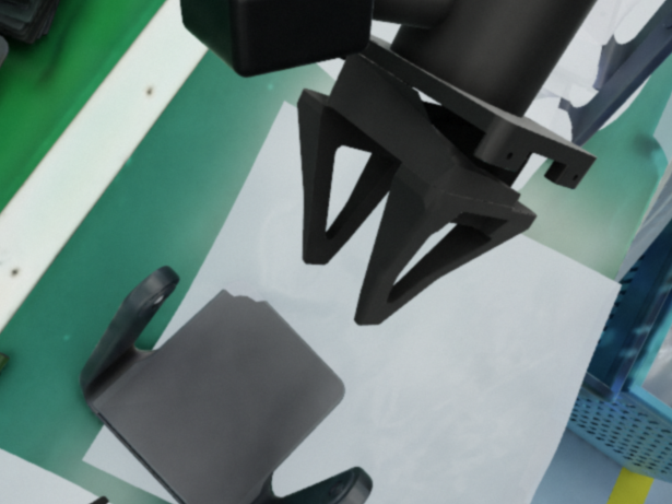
Which is further off, the dark grey plate @ column 234, row 356 or the dark u-shaped bracket @ column 115, row 348?
A) the dark grey plate
B) the dark u-shaped bracket
A
How far into the scene is the surface at column 26, row 366, counting from the camera?
A) 192 millimeters
B) 1715 millimeters
C) 827 millimeters
D) 399 millimeters
D
At what distance from the camera does the surface at column 661, row 283 appear?
A) 1281 millimeters
B) 878 millimeters
B
quick q: the surface at column 238, row 373 farther from cam than the surface at column 539, row 43?
A) No
B) Yes
B
what depth is the surface at column 160, row 129 at
A) 213 millimeters
B) 451 millimeters
B
What's the distance to the surface at column 40, row 419 from the camera position?
A) 787 millimeters
B) 395 millimeters
C) 3127 millimeters
D) 1569 millimeters
B
Depth of the surface at column 174, row 173 from the viewer?
A) 447 millimeters
B) 1648 millimeters
C) 233 millimeters
D) 859 millimeters
A
